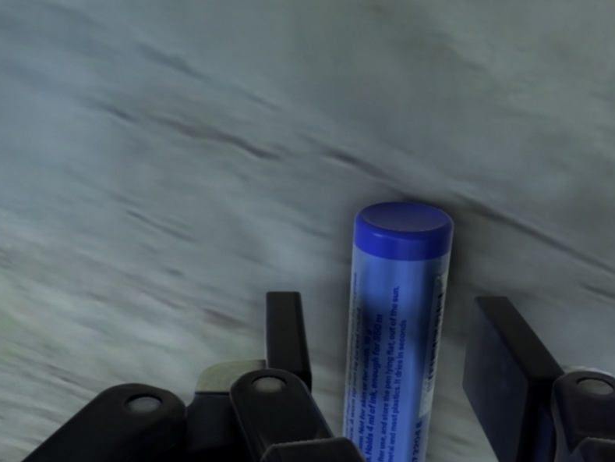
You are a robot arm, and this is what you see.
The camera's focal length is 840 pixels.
For pixel x=40, y=288, give the up-or-down offset from the gripper's boresight in the wrist image. Give it in mm. Answer in a sentence. Measured in the wrist cam image, pixel x=40, y=288's vertical distance from the end effector's aim line is 8 millimeters up.
How distant is pixel x=482, y=170 from the gripper fingertips in mm? Answer in a sentence. Distance from the claw tips to pixel x=482, y=170 is estimated at 39 millimeters.
Estimate how far pixel x=483, y=197 sits to the left or right of the gripper tips. Give it in mm. Answer in a sentence. Compared with the fingertips, pixel x=483, y=197 sits off to the side by 20 millimeters to the right.
Does pixel x=40, y=288 appear on the left or right relative to the tool tip? Answer in a sentence. To reach pixel x=40, y=288, the hand has to go left.
how far till the fingertips are even with pixel x=40, y=288
Give it in mm. Answer in a sentence. The forward offset of pixel x=40, y=288 from the gripper's fingertips along the approach axis is 7 millimeters.
